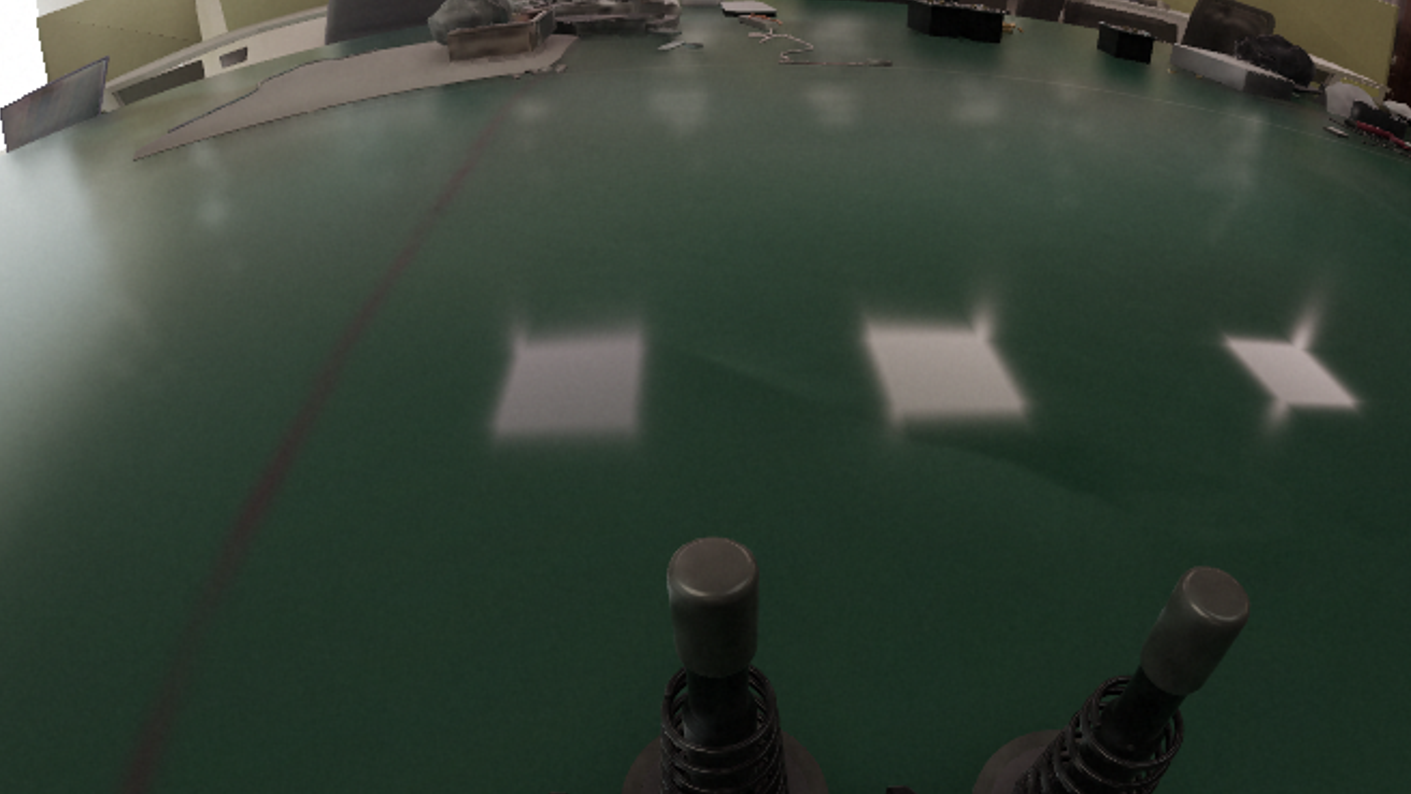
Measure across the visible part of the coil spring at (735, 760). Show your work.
True size ≈ 1.6 cm
Edges: (660, 760), (785, 760)
Size in the image = 785 - 660 = 125 px
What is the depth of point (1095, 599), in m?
0.179
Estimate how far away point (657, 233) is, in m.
0.340
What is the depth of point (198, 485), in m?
0.205
